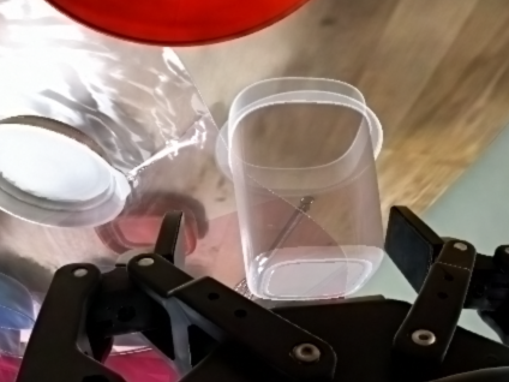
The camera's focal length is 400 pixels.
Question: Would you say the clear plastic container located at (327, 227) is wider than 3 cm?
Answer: Yes

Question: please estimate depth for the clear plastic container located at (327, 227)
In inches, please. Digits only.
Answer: 5

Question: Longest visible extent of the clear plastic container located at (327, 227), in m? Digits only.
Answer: 0.09

